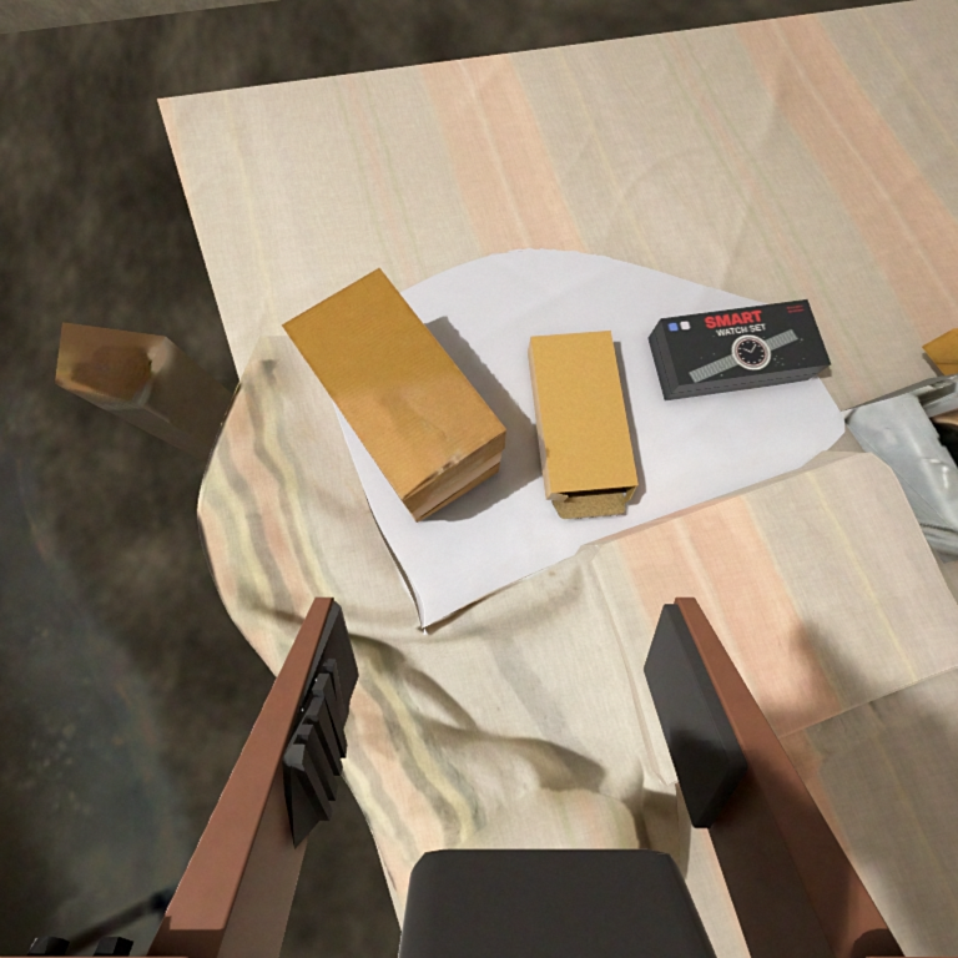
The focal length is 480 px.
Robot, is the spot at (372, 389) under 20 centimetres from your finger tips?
No
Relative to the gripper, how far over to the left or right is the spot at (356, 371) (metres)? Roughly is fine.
0.12 left
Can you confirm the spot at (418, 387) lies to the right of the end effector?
No
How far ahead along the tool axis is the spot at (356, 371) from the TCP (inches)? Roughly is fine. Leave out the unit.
14
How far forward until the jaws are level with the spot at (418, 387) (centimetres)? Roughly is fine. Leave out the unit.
35
